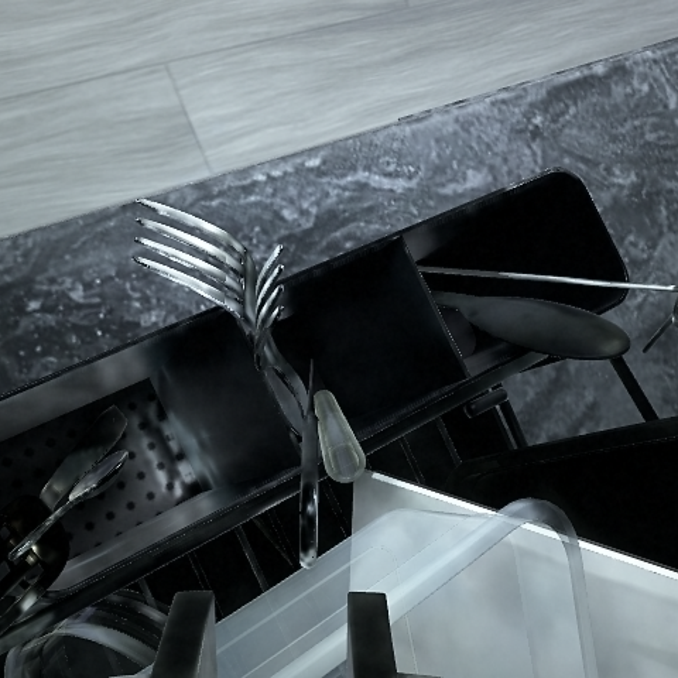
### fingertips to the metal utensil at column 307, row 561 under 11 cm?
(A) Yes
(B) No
A

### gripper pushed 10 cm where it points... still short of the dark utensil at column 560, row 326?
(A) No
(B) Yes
B

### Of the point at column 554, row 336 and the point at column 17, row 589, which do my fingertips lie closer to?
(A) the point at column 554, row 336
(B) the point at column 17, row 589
B

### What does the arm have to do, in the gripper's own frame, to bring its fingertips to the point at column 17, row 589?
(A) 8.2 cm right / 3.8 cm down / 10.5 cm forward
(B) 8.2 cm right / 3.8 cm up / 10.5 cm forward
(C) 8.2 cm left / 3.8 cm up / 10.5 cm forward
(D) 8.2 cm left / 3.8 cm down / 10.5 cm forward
D

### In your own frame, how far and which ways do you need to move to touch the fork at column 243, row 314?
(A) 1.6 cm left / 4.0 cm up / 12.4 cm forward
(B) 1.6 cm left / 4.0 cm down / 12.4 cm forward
A

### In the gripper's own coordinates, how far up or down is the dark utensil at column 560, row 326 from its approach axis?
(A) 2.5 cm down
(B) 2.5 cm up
B

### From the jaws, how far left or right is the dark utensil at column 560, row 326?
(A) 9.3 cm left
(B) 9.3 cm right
B

